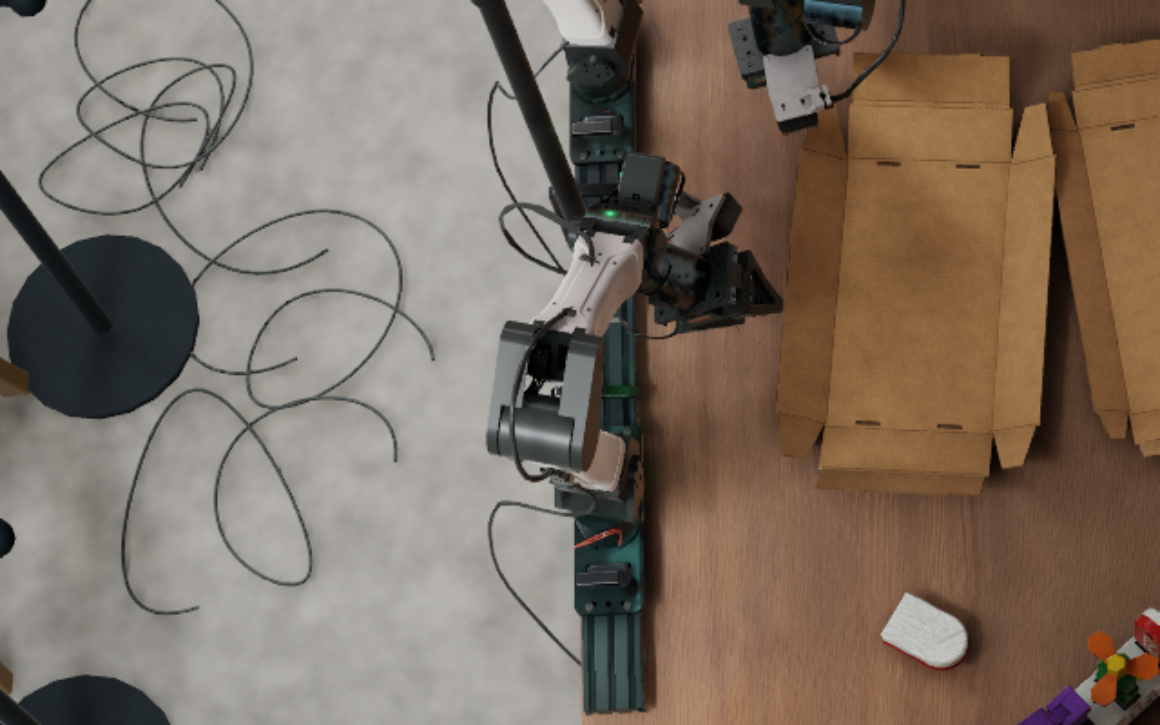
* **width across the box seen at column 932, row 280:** 0.3 m.
